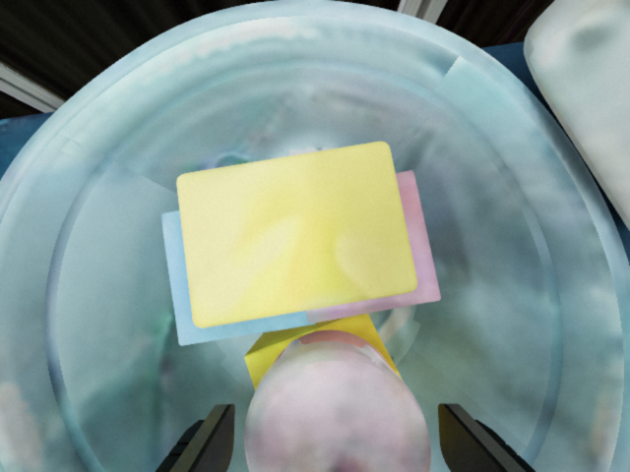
planar TCP move to the spot at (164, 192) (meters): left by 0.100 / up by 0.110
alignment offset from the gripper's centerline to the spot at (454, 297) (meters): right by 0.084 / up by 0.044
remaining fingertip advance to the spot at (443, 370) (meters): 0.041
